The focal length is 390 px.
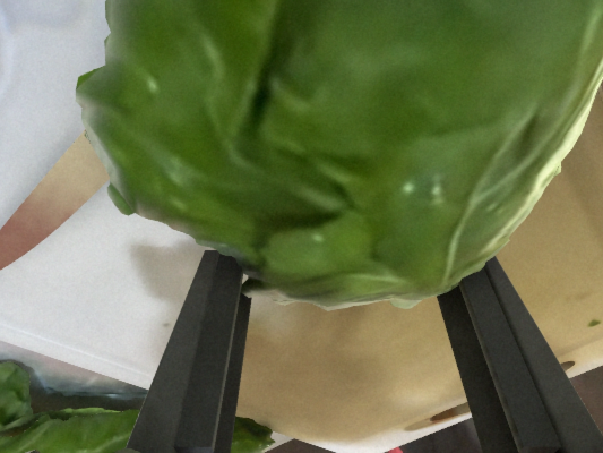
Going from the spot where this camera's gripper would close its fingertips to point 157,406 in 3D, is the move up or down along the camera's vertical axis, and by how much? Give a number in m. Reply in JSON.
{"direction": "down", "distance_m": 0.027}

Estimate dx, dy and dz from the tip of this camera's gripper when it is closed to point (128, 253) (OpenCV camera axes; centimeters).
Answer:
(-9.2, 0.1, 4.7)

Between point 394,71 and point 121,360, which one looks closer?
point 394,71

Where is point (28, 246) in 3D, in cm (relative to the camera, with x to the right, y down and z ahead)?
(-10.9, 0.8, 15.9)

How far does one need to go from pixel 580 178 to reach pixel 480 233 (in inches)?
4.42

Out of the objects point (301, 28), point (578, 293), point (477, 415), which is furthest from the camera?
point (578, 293)

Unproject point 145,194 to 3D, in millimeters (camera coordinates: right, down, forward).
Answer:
(-36, -7, 90)

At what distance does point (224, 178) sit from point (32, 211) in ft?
0.350

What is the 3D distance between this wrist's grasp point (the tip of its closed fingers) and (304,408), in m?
0.209

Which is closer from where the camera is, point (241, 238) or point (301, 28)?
point (301, 28)

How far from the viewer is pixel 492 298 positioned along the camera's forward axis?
10.4 centimetres

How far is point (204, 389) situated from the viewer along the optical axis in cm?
8.7

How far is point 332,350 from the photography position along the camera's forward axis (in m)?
0.245

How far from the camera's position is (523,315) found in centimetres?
9.8

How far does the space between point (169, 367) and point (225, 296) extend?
0.023 m

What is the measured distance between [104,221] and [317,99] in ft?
0.421

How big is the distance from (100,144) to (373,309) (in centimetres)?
17.1

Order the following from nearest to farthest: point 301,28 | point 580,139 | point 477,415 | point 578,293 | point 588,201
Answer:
1. point 301,28
2. point 477,415
3. point 580,139
4. point 588,201
5. point 578,293

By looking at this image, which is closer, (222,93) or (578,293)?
(222,93)

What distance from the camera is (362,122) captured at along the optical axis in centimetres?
7.0

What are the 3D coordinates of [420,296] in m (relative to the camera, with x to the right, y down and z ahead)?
(0.034, 0.020, 0.111)

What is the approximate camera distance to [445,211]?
0.085 metres

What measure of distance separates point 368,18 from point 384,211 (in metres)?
0.038

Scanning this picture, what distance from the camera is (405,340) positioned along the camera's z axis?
0.803 ft

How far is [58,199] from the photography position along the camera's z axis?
14.5 centimetres

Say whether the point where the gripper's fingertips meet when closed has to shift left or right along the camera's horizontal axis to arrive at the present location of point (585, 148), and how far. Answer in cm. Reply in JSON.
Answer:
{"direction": "right", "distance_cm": 10.3}

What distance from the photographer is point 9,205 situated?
0.154 meters
